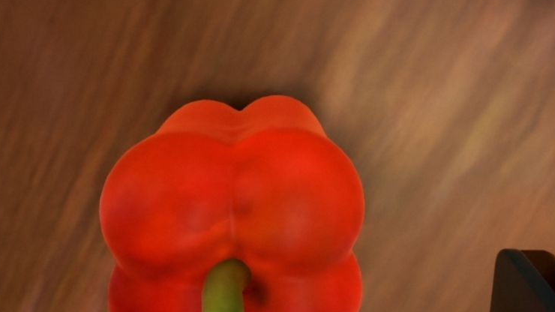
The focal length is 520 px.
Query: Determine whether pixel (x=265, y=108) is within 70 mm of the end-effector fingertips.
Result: Yes
